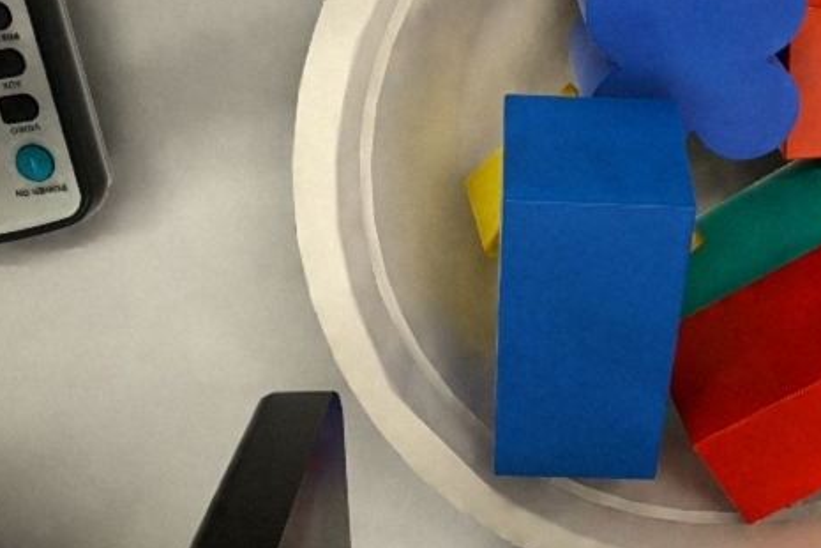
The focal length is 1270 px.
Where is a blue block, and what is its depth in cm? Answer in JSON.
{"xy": [604, 257], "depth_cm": 19.2}
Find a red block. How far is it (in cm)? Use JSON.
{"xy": [791, 338], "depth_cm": 22.4}
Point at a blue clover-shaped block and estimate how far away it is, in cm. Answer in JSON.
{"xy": [645, 7], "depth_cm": 20.5}
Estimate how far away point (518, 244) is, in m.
0.191
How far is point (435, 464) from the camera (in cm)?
22.5
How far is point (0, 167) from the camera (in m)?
0.244
